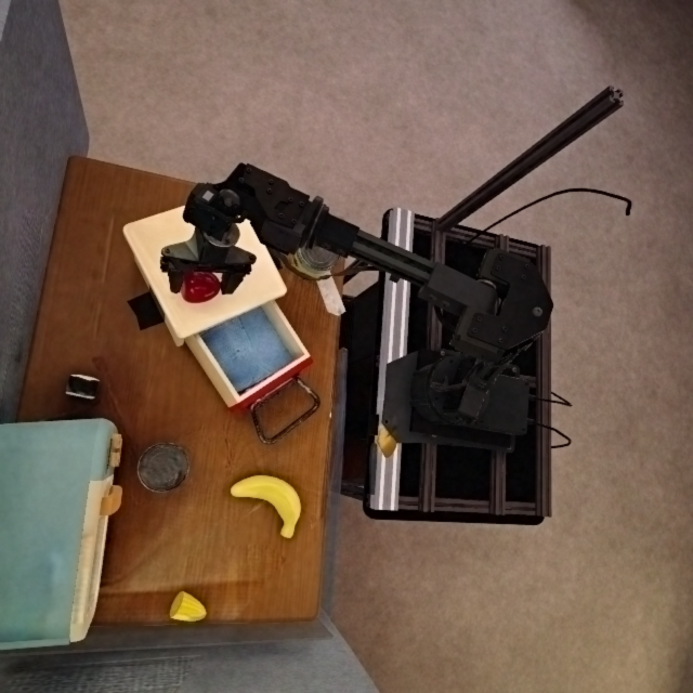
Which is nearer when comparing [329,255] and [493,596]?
[329,255]

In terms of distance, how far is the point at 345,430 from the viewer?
4.199ft

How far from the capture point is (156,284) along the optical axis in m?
0.602

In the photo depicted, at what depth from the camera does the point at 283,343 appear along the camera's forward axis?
27.76 inches

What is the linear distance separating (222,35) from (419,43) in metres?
0.689

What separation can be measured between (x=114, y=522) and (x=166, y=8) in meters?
1.489

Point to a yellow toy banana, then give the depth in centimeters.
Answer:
(257, 483), 67.6 centimeters

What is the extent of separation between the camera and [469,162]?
1769 mm

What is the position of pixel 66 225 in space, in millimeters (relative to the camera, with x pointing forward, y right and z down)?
(673, -370, -159)

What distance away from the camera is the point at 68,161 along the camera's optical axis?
2.258 ft

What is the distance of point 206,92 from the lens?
1.479 meters

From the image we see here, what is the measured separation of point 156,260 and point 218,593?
0.431 m

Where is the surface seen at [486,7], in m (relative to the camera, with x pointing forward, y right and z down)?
(1.923, 0.529, -1.282)

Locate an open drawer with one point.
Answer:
[212,369]

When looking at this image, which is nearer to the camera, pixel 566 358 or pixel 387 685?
pixel 387 685

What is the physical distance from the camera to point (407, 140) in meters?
1.696

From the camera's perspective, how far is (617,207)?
1985 mm

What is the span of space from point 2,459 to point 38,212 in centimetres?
28.6

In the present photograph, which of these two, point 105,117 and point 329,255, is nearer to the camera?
point 329,255
